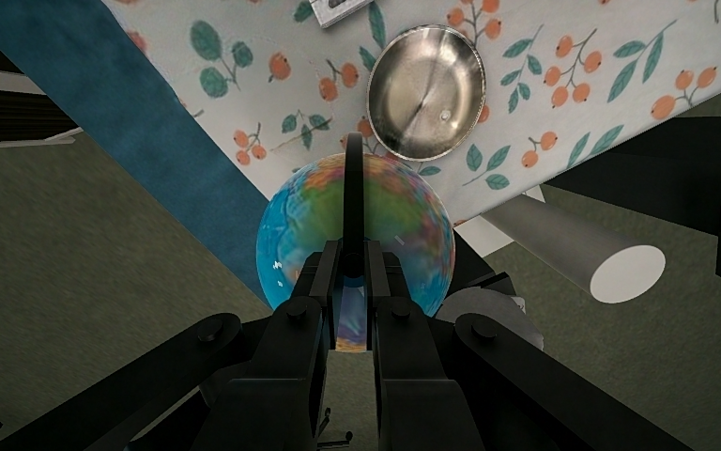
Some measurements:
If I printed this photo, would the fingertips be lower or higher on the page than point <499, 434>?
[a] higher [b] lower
a
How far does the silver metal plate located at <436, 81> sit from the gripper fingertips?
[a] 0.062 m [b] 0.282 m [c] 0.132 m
b
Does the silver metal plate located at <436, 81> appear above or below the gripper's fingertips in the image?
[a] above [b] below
a
